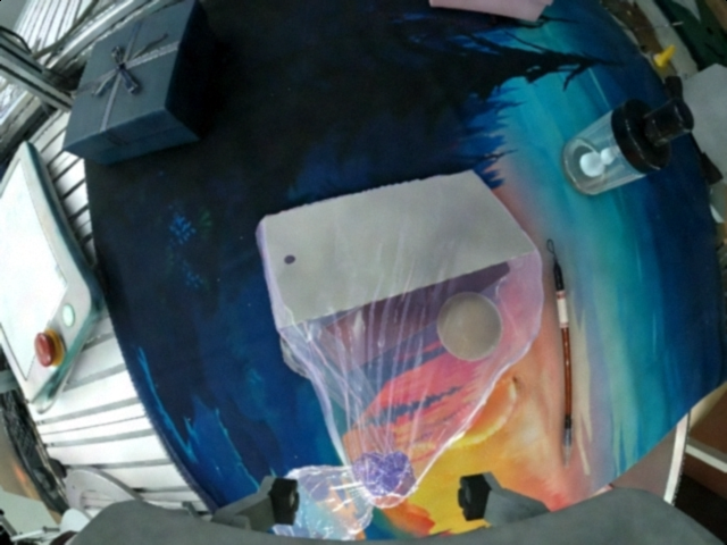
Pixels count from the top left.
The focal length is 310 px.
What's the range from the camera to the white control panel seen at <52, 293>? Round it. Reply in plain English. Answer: The camera is 0.23 m from the white control panel seen at <52, 293>.
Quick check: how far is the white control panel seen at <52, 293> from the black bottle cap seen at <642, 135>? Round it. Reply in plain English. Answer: Close to 0.59 m.
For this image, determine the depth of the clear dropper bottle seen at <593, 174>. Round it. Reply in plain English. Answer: Roughly 0.23 m from the viewpoint.
